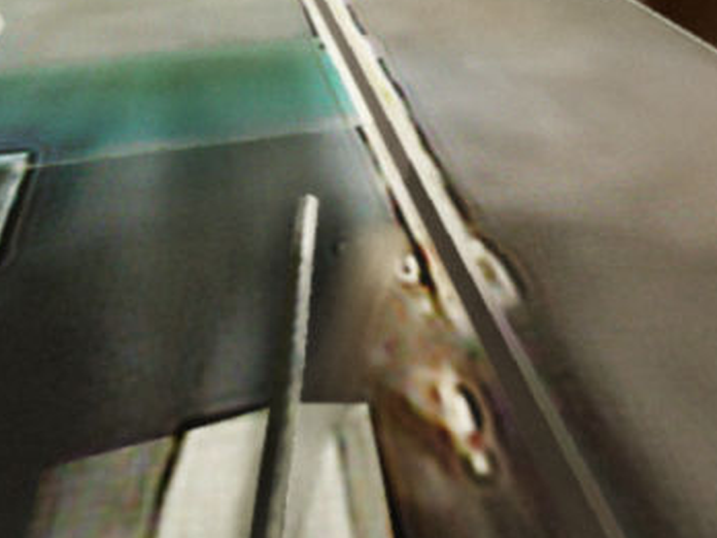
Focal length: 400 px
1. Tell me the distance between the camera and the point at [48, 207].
approx. 8.9 cm
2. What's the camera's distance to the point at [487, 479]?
approx. 6.9 cm
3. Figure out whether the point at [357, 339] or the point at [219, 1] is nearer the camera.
the point at [357, 339]
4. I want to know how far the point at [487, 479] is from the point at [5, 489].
approx. 7.6 cm
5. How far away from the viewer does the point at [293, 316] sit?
approx. 7.2 cm
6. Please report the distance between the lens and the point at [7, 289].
approx. 7.6 cm
